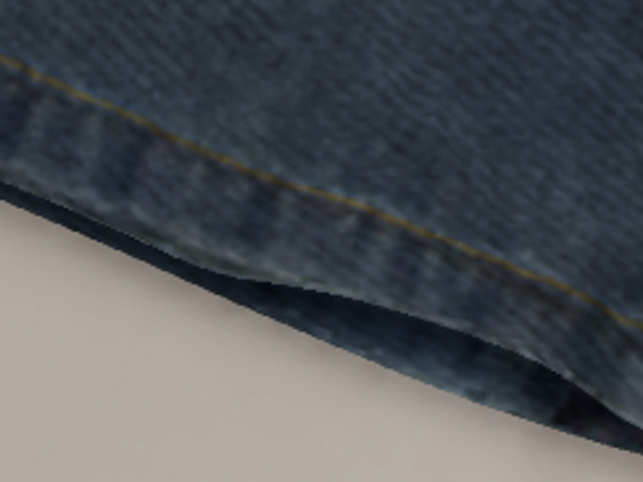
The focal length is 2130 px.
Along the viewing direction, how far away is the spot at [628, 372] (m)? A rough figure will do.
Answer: ~0.30 m
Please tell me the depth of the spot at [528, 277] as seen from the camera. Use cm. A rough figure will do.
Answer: ~31 cm
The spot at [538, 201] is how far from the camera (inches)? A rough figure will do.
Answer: ~12 in
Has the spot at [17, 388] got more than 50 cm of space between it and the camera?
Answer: no
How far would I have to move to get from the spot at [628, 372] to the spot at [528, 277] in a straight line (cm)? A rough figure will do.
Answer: ~2 cm
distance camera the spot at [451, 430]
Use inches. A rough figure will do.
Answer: ~13 in
